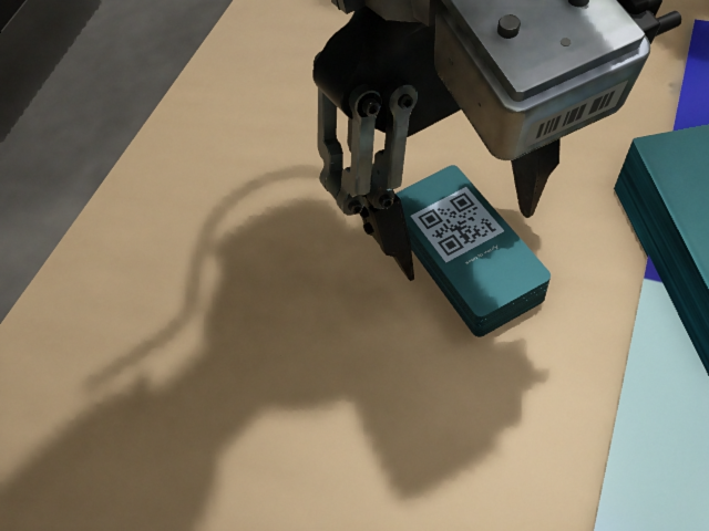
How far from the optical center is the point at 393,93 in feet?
0.667

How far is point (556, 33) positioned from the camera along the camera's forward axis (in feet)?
0.492

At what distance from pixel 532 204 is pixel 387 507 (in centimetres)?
15.3

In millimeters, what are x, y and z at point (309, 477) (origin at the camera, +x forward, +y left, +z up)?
(268, 20, -93)

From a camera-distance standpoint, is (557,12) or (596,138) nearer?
(557,12)

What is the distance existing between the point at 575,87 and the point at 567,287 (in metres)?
0.168

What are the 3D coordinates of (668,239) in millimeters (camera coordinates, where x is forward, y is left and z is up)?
(288, -147, 12)

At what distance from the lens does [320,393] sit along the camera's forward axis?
28.8cm

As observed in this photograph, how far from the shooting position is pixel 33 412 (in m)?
0.304

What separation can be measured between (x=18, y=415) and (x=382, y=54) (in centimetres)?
25.0

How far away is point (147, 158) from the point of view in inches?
15.22

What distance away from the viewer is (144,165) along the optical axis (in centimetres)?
38.4

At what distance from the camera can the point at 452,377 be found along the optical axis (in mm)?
283

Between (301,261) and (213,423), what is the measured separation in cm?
9.5

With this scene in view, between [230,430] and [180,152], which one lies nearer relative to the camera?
[230,430]

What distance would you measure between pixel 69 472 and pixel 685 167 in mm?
327

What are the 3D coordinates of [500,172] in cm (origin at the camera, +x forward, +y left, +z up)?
(34.3, -8.1, 5.2)

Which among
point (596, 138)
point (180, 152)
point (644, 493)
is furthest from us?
point (180, 152)

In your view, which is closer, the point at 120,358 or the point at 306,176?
the point at 120,358

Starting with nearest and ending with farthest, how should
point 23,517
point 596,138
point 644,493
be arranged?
point 644,493
point 23,517
point 596,138

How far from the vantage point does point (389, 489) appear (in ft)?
0.857

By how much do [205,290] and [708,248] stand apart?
24.5 cm

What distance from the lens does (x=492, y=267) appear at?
0.286 metres
